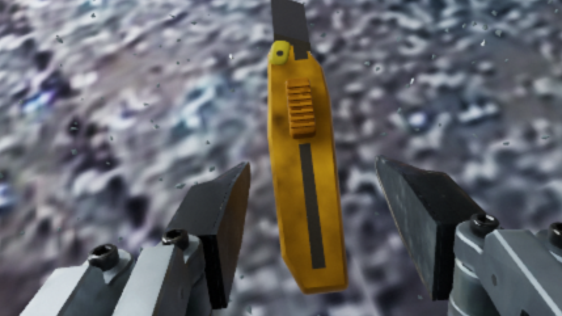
<question>In the eye-in-hand camera, how far vertically is point <283, 70> from the gripper's approach line?
a) up by 3 cm b) down by 3 cm</question>
<answer>a) up by 3 cm</answer>
<question>Before grasping point <283, 70>, should you move the gripper right?
a) Yes b) No</question>
<answer>b) No</answer>
<question>How far must the arm move sideways so the gripper is aligned with point <284, 49> in centimetres? A rough figure will do.</question>
<answer>Left by 1 cm</answer>
<question>How much reach is still needed along the approach axis to get level with point <284, 49>?
a) 2 cm b) 3 cm</question>
<answer>b) 3 cm</answer>
